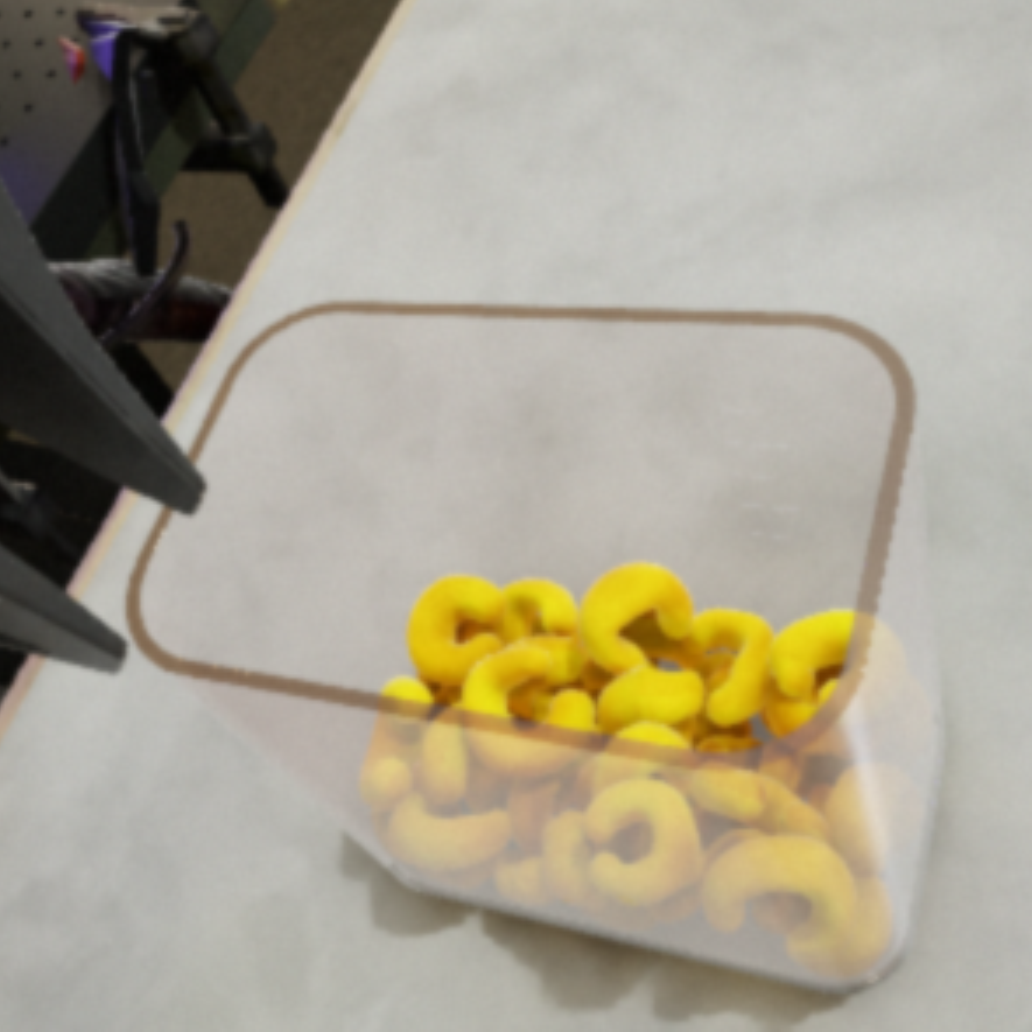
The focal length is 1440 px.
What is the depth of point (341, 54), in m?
1.993
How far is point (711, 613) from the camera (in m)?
0.395
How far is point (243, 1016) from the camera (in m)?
0.417
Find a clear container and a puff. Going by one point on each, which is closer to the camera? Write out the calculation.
Clear container: pixel (498, 439), depth ≈ 37.0 cm
Puff: pixel (442, 610), depth ≈ 41.5 cm
Compare the depths: 37.0 < 41.5
Answer: clear container
